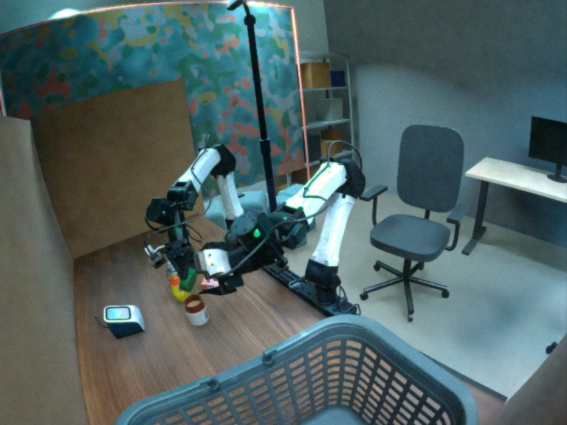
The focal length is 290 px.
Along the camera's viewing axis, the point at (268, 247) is 23 inches out.
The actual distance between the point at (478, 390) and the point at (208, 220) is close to 56 inches.
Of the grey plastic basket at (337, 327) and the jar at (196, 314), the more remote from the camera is the jar.
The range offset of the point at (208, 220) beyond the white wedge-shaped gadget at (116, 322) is 32 inches.
